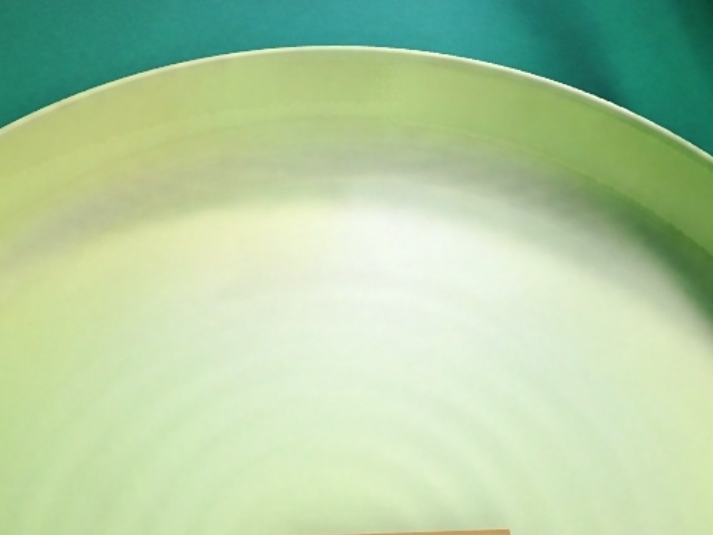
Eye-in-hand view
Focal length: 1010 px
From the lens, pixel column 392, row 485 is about 161 millimeters away.
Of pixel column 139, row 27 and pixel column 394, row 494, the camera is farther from pixel column 139, row 27.
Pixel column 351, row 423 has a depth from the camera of 167 millimeters.
